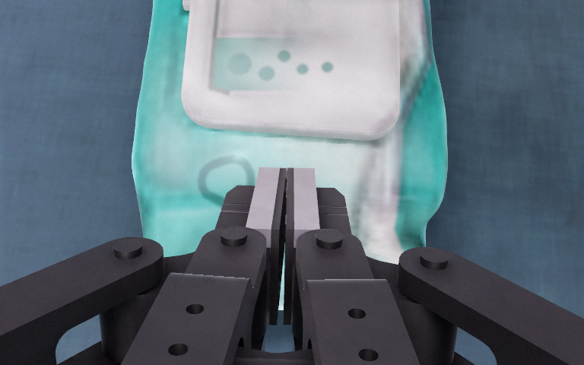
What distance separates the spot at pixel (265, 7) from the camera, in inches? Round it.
about 8 inches
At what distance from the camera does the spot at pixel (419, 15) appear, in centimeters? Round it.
about 21 centimeters
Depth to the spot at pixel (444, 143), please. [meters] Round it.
about 0.20 meters
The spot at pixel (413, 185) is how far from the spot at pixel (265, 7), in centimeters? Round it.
about 7 centimeters
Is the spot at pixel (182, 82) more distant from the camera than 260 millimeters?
no
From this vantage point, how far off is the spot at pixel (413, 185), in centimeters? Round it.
about 19 centimeters
